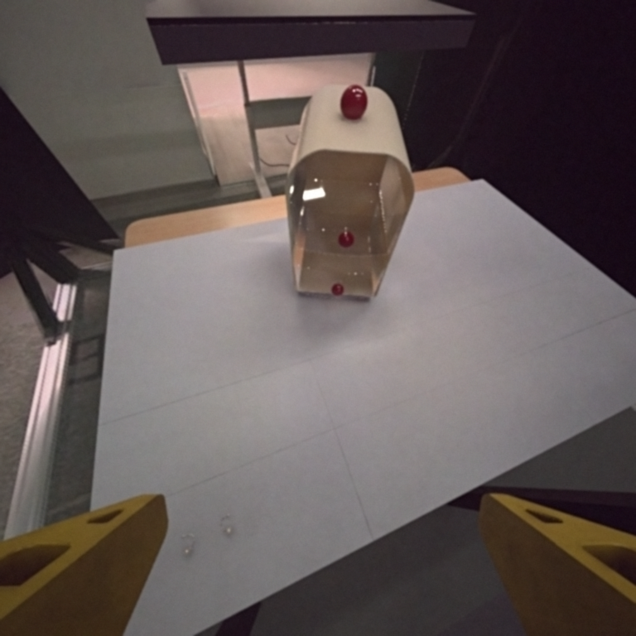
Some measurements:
The depth of the cream dome topped box at column 338, row 152 is 33.8 centimetres.
The point at column 571, row 496 and the point at column 633, row 512 sit about 9.9 centimetres from each other.
The point at column 575, row 602 has a depth from the camera of 4.8 centimetres.
The point at column 605, row 513 sits 34.9 centimetres from the camera.
The photo places the point at column 137, row 550 at a depth of 6.3 centimetres.
Seen from the camera, the point at column 356, row 111 lies at a depth of 22.4 centimetres.
